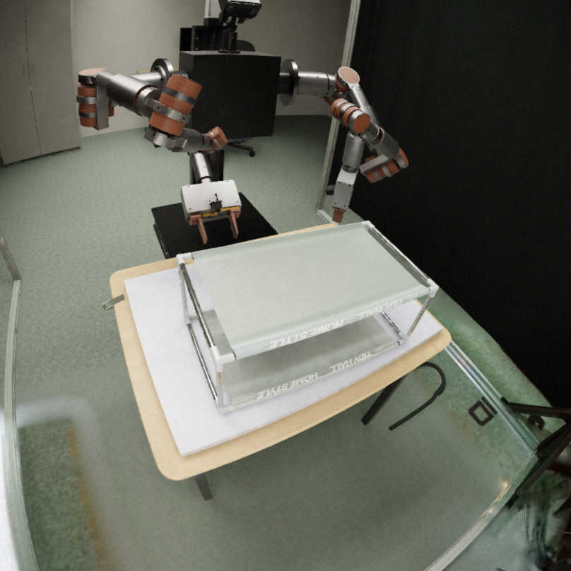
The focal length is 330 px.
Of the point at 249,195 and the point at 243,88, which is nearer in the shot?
the point at 243,88

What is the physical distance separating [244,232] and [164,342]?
77.0cm

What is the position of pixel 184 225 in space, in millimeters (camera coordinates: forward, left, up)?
(1363, 432, 253)

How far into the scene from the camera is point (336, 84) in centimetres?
102.0

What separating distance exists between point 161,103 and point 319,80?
68.5 cm

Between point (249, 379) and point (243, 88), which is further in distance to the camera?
point (243, 88)

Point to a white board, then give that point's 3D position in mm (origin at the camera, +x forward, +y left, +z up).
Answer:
[189,422], at (580, 178, -264)

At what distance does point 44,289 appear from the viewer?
4.777 feet

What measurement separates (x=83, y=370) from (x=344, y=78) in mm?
1529

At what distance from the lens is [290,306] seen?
582 mm

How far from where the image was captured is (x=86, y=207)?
2.05m

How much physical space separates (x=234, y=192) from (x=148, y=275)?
32.2 cm

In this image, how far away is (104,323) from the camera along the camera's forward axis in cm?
138.9

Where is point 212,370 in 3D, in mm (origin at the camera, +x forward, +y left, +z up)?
(674, 152, -181)

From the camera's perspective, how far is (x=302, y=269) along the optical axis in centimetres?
65.8

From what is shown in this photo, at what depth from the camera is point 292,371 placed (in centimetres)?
69.6

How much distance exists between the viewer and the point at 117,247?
5.857 feet

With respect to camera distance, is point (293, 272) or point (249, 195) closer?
point (293, 272)
